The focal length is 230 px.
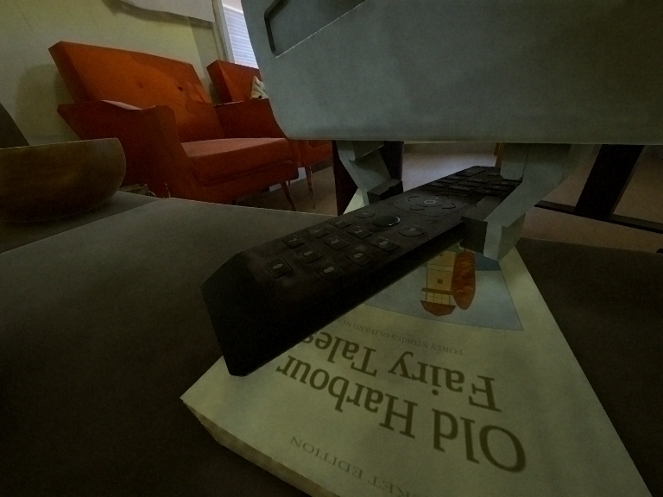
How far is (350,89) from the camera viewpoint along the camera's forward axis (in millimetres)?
86

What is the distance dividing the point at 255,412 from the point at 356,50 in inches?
4.95

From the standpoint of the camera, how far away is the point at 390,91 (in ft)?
0.242

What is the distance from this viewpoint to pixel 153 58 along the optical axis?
1161mm

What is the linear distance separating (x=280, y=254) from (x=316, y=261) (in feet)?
0.049

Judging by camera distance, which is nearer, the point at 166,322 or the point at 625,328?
the point at 625,328

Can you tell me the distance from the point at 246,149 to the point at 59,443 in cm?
116.2

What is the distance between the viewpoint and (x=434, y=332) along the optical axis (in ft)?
0.344

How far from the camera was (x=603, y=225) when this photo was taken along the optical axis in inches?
43.89

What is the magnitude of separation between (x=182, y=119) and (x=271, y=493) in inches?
63.51

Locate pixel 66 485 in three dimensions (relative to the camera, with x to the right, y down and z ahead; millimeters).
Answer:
(-94, 84, 83)

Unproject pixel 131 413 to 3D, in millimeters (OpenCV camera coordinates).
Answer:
(-88, 72, 102)

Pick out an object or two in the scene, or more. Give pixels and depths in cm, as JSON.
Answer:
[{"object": "brown bowl", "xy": [68, 176], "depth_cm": 39.6}, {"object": "dark remote control", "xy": [283, 309], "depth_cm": 5.7}]

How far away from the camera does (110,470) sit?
85 millimetres

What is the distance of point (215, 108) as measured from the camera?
4.725ft

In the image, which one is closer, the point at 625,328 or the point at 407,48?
the point at 407,48

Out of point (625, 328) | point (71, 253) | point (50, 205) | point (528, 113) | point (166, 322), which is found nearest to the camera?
point (528, 113)

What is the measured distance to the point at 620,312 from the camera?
119 mm
